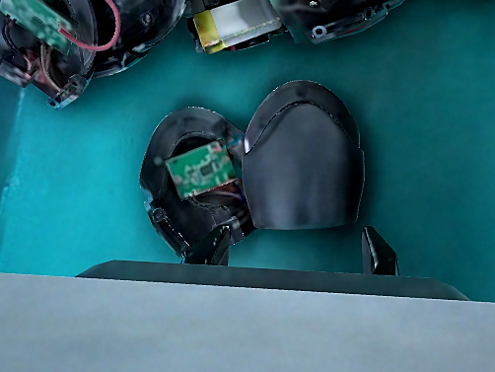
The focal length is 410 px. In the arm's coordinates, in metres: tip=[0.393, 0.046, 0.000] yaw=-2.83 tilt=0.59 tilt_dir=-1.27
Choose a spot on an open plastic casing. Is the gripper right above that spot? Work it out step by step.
Open plastic casing: at (13, 4)
Going straight down, the gripper lands at: (296, 216)
Offset right in the image ~ -0.106 m
Offset up in the image ~ 0.082 m
Image right, in the arm's axes = (cos(yaw), sin(yaw)) = (cos(-2.83), sin(-2.83)) = (-0.952, -0.307)
Image up, in the arm's axes = (-sin(yaw), cos(yaw)) = (0.307, -0.952)
Move = offset right * image right + offset up * image up = -0.106 * (-0.952, -0.307) + 0.082 * (0.307, -0.952) = (0.126, -0.046) m
Goal = tip + move = (0.393, 0.046) + (0.126, -0.046) = (0.519, 0.000) m
Length of the move = sqrt(0.126**2 + (-0.046)**2) = 0.134 m
Lined up (within 0.02 m)? 0.134 >= 0.02, so no
